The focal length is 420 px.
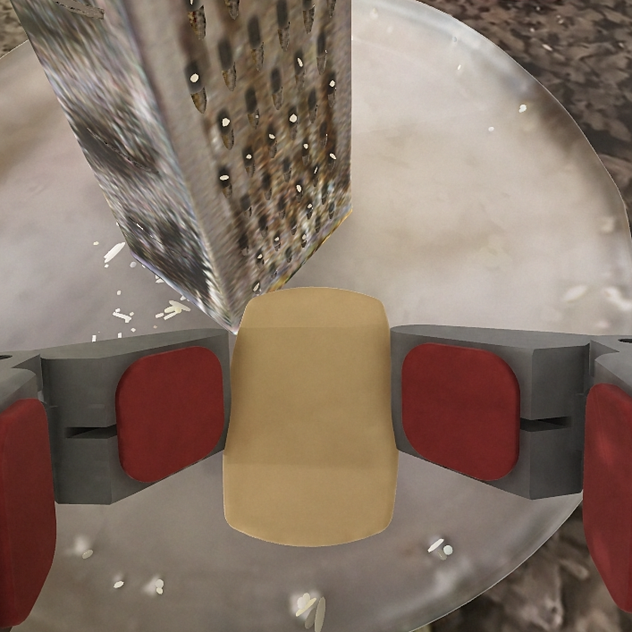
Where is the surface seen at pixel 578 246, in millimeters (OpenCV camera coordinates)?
(125, -33, 201)

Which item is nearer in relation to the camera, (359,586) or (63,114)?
(359,586)

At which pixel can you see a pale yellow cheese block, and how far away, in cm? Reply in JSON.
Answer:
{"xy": [328, 361], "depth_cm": 13.3}

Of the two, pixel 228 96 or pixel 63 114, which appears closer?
pixel 228 96

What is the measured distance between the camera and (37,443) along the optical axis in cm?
7.1

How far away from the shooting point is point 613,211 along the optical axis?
197mm

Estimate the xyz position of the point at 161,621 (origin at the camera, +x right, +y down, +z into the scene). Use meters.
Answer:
(-0.050, 0.099, 0.139)

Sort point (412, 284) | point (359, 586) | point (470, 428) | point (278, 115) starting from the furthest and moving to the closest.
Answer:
point (412, 284) > point (359, 586) > point (278, 115) > point (470, 428)

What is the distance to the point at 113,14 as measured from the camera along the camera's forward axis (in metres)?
0.08

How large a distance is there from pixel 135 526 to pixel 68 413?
3.36 inches

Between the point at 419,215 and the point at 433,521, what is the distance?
0.452 ft

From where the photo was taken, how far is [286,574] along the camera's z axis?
0.15 meters

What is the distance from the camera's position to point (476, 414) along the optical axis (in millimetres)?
100

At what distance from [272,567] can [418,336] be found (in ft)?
0.34

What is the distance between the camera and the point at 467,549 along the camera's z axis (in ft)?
0.48

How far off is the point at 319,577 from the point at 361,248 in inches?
5.40

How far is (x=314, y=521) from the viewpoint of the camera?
0.12m

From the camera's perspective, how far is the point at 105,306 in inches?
7.60
